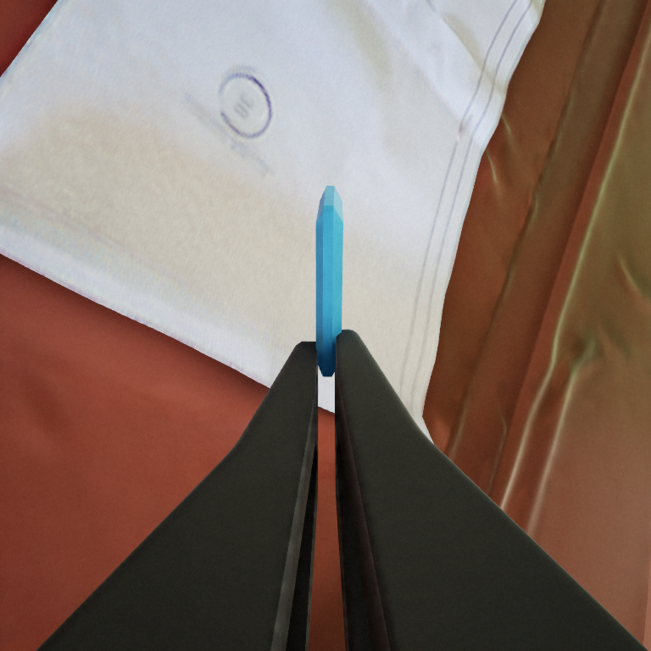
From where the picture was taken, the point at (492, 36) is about three hundred thirty-eight millimetres away.
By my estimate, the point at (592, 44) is four hundred twenty millimetres from the camera.
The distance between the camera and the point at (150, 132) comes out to two hundred ten millimetres.
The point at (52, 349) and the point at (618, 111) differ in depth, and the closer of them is the point at (52, 349).
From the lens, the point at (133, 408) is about two hundred ten millimetres away.
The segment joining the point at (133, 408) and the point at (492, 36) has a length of two hundred eighty-three millimetres.
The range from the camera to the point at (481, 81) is three hundred twenty-nine millimetres.
